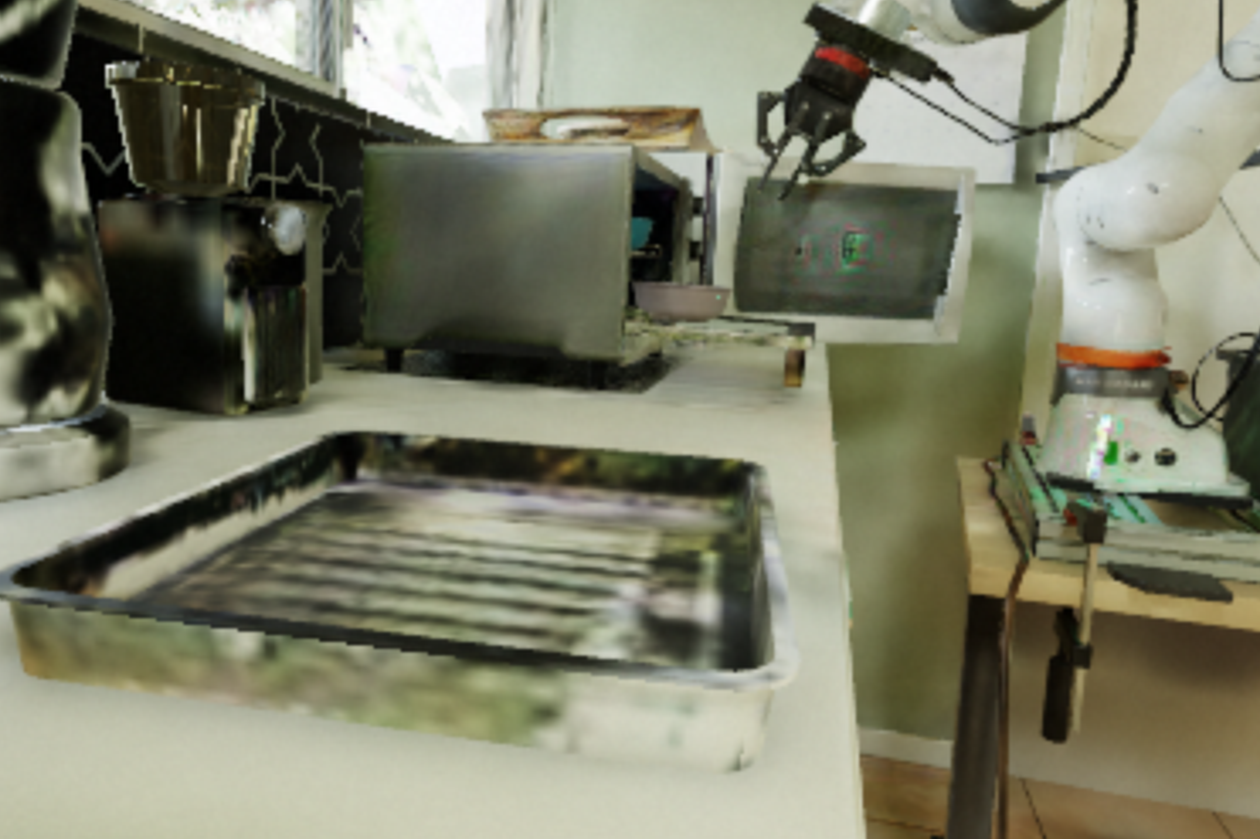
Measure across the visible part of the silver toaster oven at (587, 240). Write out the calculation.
Real size ≈ 27.0 cm
Opposite edges: (576, 386), (595, 142)
Size in the image = √((595 − 576)² + (386 − 142)²) = 245 px
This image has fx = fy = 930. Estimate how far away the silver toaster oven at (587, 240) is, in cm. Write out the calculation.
Distance = focal length × real size / size in the image = 930 × 27.0 / 245 = 102.5 cm
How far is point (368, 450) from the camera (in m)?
0.546
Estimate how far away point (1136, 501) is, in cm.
105.3
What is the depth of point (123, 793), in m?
0.229
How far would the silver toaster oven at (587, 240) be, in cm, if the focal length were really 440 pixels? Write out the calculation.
Distance = focal length × real size / size in the image = 440 × 27.0 / 245 = 48.5 cm
